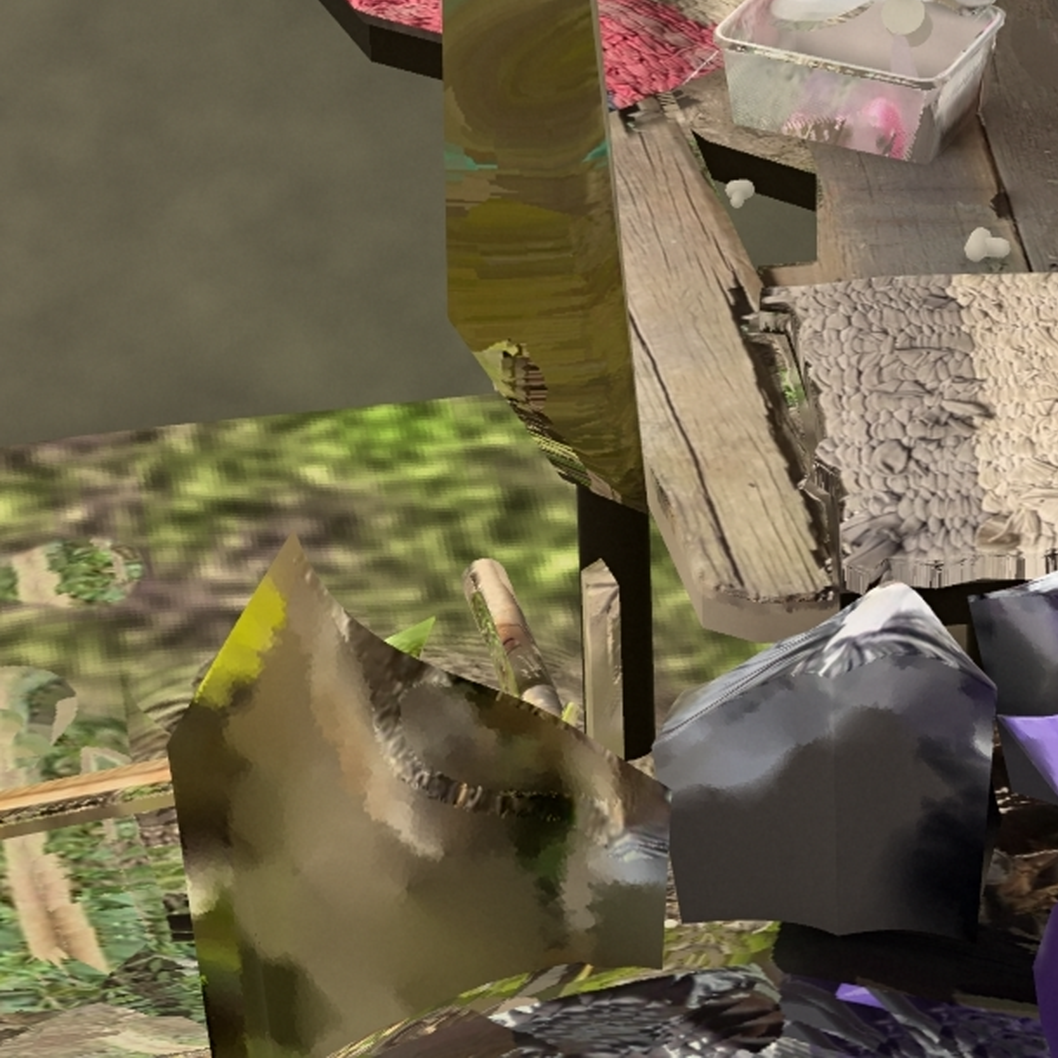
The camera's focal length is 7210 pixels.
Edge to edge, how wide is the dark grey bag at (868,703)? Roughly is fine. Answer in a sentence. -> I'd say 0.2 meters.
